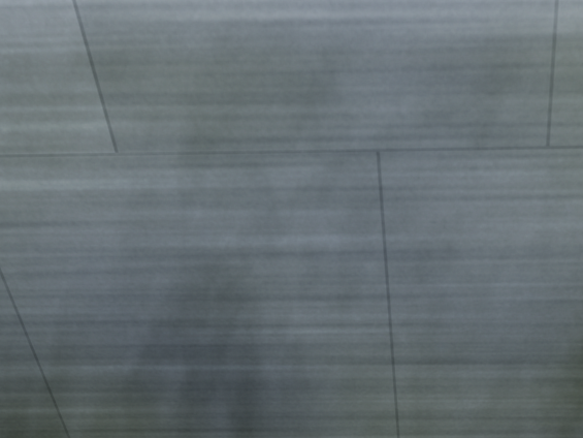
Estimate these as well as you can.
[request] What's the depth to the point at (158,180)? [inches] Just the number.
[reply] 40.9
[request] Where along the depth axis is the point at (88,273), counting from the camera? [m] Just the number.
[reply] 1.128
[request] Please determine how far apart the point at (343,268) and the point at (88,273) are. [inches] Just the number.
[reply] 12.8
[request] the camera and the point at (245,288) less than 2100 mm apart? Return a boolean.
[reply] true
